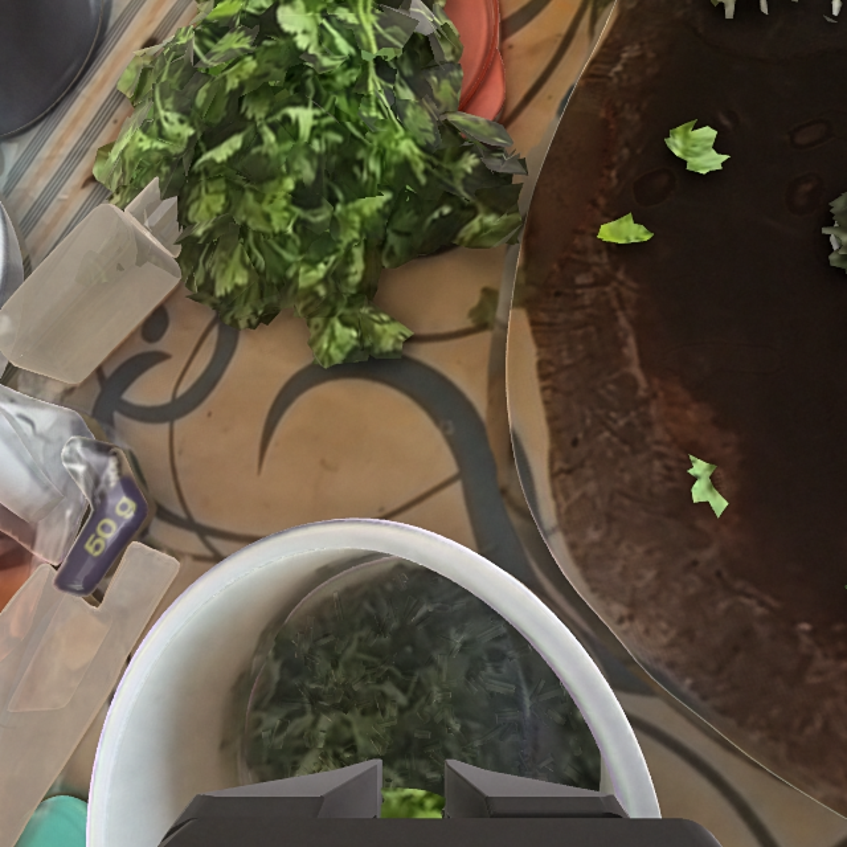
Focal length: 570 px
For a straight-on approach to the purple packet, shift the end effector 13 centimetres left and 6 centimetres up.
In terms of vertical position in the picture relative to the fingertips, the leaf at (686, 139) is further up.
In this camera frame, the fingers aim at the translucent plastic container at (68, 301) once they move up.
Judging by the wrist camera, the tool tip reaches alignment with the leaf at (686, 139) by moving up.
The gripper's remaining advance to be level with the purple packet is 10 centimetres.
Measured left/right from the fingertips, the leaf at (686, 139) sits 10 centimetres right.
